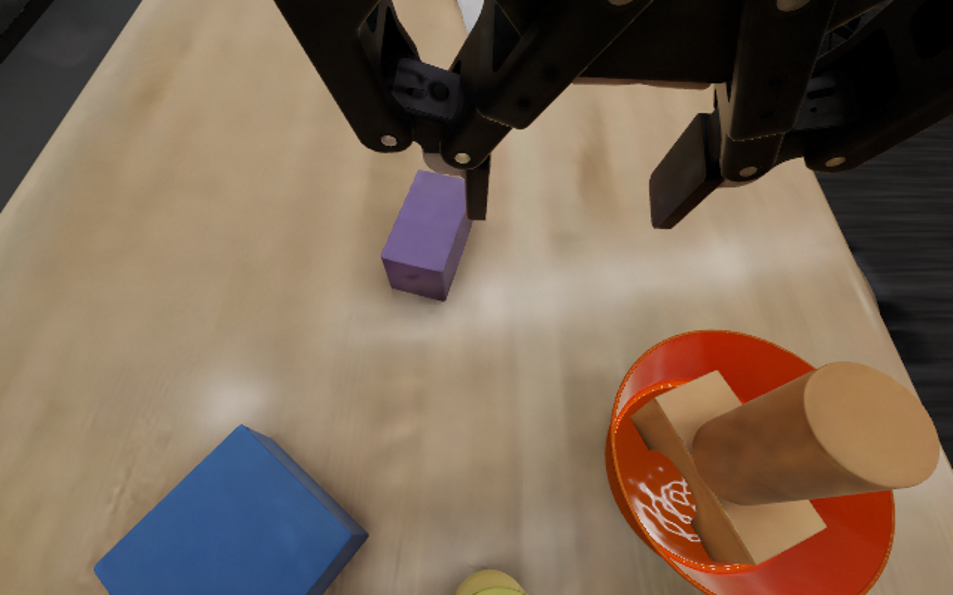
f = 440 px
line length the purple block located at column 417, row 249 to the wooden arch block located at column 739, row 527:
20.4 centimetres
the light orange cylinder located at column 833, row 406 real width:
4.3 centimetres
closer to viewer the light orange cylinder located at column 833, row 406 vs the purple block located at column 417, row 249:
The light orange cylinder
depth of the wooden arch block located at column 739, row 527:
18.7 centimetres
